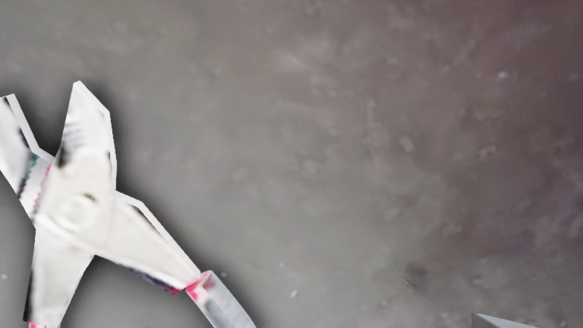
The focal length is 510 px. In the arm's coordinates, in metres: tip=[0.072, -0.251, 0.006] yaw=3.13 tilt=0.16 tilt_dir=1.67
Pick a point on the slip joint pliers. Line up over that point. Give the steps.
Slip joint pliers: pixel (58, 185)
Where the gripper would land: (289, 225)
Gap right in the image ≈ -0.076 m
Gap up in the image ≈ 0.023 m
Image right, in the arm's axes = (cos(yaw), sin(yaw)) = (cos(3.13), sin(3.13)) = (-1.000, 0.012)
Image up, in the arm's axes = (-sin(yaw), cos(yaw)) = (-0.012, -1.000)
Move = gap right × image right + gap up × image up = -0.076 × (-1.000, 0.012) + 0.023 × (-0.012, -1.000) = (0.076, -0.024) m
New position = tip + move = (0.072, -0.251) + (0.076, -0.024) = (0.148, -0.275) m
Distance to move = √(0.076² + (-0.024)²) = 0.080 m
Already lined up (within 0.02 m)? 0.080 ≥ 0.02, so no
